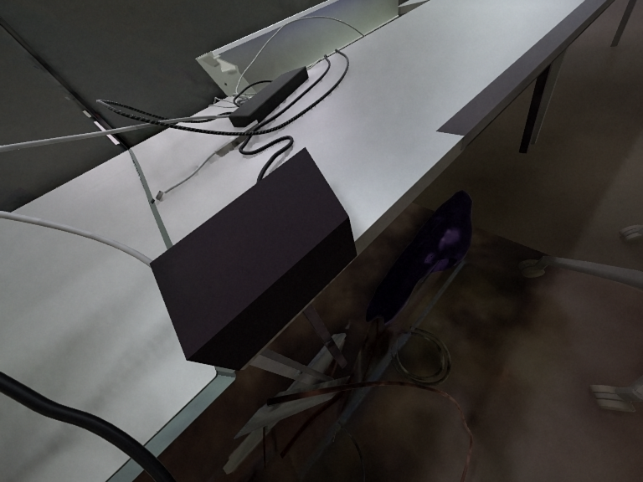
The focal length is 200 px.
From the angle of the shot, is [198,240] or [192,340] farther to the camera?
[198,240]

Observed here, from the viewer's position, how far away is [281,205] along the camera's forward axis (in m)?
0.17

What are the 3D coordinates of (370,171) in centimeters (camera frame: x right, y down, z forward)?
(6.0, -8.6, 24.9)

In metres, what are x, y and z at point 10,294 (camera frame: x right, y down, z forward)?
(-0.437, 0.075, 0.286)

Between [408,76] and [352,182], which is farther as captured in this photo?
[408,76]

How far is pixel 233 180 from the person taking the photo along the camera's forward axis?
0.32m

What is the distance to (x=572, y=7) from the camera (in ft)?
1.33

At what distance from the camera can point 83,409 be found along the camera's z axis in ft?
0.52

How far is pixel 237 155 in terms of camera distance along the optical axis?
38.0cm

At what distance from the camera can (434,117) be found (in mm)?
287

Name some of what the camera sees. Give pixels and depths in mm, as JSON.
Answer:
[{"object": "slim black box", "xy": [264, 106], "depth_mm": 459}, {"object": "cable", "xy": [138, 254], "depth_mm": 190}, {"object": "dark box", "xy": [228, 290], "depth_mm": 129}]

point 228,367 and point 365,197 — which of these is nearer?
point 228,367

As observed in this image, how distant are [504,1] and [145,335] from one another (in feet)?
3.49

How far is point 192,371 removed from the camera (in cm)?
15.5

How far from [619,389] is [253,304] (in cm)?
94.3

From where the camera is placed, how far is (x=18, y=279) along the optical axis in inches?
11.96

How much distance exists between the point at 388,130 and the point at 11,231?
79.1 cm

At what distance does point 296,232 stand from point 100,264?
311 millimetres
